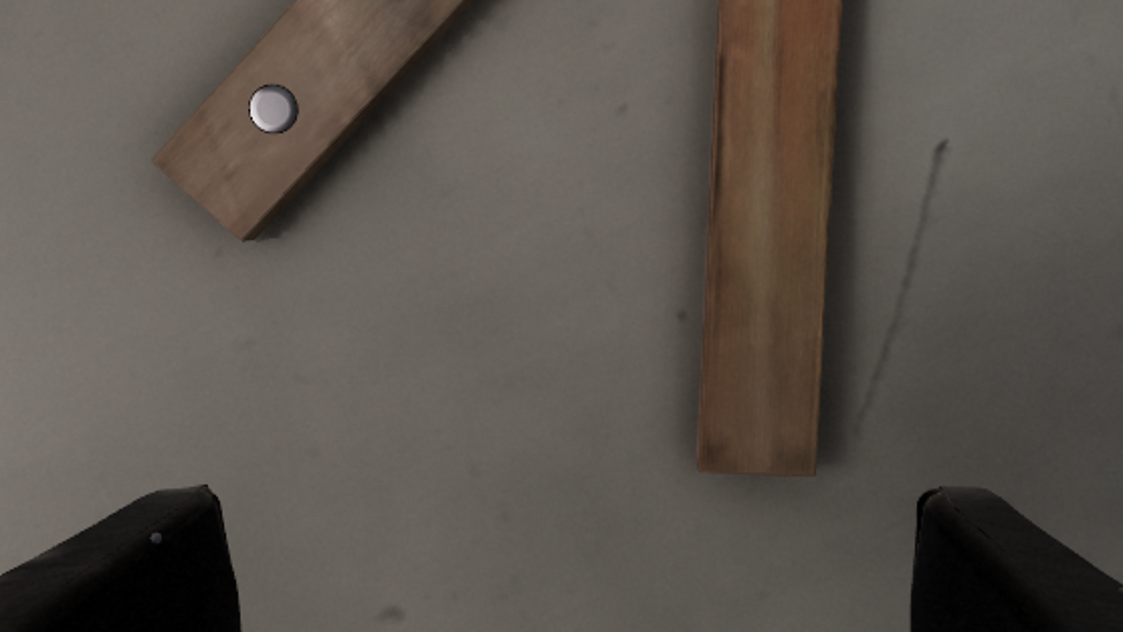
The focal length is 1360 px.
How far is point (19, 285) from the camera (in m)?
0.207
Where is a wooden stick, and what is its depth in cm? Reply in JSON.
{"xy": [372, 29], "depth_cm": 19.6}
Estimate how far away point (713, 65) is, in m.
0.203
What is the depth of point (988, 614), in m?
0.098
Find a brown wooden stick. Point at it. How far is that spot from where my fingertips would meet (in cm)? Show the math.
Where the fingertips would meet: at (577, 571), depth ≈ 12.3 cm
Brown wooden stick: at (786, 19), depth ≈ 19.7 cm
Ahead = object depth − fingertip depth = 19.7 − 12.3 = 7.4 cm
Right of the fingertips ≈ 2.7 cm
Down from the fingertips ≈ -6.9 cm
Straight-line distance = √(ahead² + right² + down²) = √(7.4² + 2.7² + (-6.9)²) = 10.5 cm
